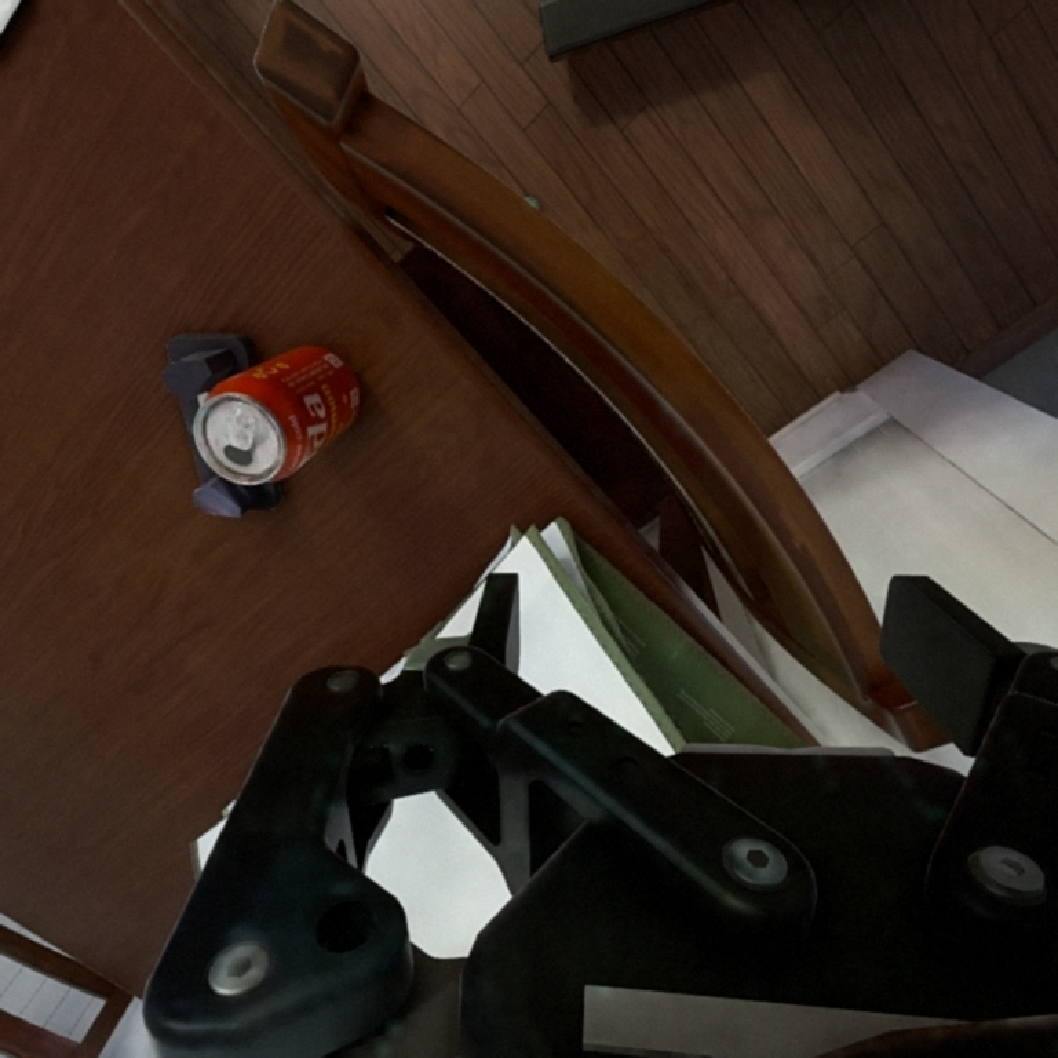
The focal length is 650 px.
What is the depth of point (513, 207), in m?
0.264
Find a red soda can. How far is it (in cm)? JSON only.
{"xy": [284, 405], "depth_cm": 38.1}
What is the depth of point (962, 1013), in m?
0.058
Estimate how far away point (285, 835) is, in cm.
7.6
